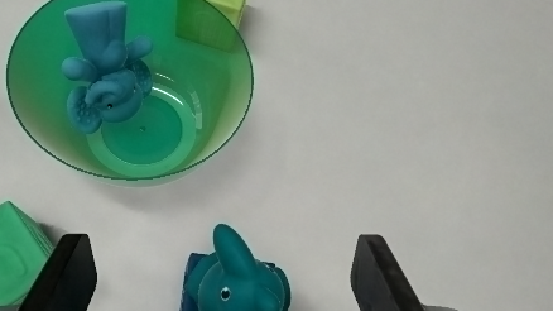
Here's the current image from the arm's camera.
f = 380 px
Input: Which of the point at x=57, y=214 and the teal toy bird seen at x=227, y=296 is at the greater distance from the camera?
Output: Given the point at x=57, y=214 and the teal toy bird seen at x=227, y=296, the farther one from the lens is the point at x=57, y=214.
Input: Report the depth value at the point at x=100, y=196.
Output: The point at x=100, y=196 lies at roughly 27.6 centimeters from the camera.
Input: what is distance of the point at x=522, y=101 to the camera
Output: The point at x=522, y=101 has a depth from the camera of 43.7 centimeters.
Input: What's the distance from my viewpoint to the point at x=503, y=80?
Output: The range from the camera to the point at x=503, y=80 is 44.3 centimeters.
